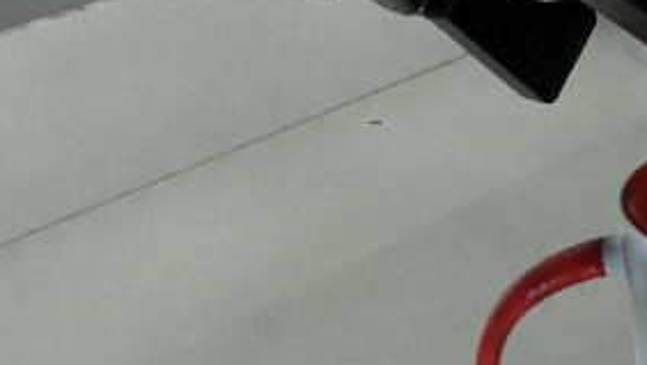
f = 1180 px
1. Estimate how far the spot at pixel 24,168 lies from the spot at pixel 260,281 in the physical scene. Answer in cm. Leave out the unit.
14.9
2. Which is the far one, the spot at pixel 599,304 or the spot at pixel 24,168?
spot at pixel 24,168
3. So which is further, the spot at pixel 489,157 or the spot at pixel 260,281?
spot at pixel 489,157
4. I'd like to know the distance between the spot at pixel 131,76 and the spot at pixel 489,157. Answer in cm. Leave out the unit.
18.8
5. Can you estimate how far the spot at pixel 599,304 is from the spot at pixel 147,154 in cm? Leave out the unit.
26.7
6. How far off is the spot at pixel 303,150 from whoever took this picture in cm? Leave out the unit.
64.9
